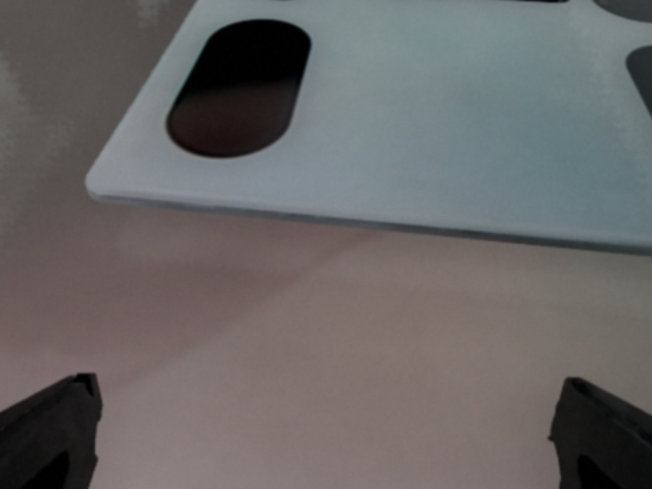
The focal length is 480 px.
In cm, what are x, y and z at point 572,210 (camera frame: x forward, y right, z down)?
(15.3, 7.7, -1.1)

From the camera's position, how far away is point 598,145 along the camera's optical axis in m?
0.173

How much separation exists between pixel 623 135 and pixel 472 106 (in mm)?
54

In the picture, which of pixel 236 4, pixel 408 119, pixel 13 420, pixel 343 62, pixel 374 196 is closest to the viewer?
pixel 13 420

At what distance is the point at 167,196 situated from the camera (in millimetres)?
154

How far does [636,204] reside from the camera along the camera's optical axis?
15.5 cm

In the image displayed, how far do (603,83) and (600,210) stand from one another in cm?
7.5

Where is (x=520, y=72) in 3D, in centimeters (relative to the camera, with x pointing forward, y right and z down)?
(20.2, 8.1, -7.2)

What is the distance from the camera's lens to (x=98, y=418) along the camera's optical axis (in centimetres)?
9.6

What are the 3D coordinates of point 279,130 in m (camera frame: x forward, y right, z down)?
(0.175, -0.017, -0.042)

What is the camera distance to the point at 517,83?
197mm

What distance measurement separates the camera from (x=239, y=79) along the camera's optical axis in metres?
0.196

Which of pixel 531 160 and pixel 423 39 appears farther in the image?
pixel 423 39

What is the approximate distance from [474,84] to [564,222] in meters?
0.075

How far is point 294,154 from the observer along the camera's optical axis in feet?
0.548

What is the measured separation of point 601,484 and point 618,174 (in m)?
0.114

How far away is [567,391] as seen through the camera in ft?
0.293

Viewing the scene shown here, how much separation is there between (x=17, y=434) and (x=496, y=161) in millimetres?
152

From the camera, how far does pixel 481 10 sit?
23.6cm

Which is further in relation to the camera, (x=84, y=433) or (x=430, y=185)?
(x=430, y=185)

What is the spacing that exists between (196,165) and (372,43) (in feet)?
0.343

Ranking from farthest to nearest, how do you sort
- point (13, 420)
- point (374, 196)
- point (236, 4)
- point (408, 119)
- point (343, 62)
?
point (236, 4) > point (343, 62) > point (408, 119) > point (374, 196) > point (13, 420)
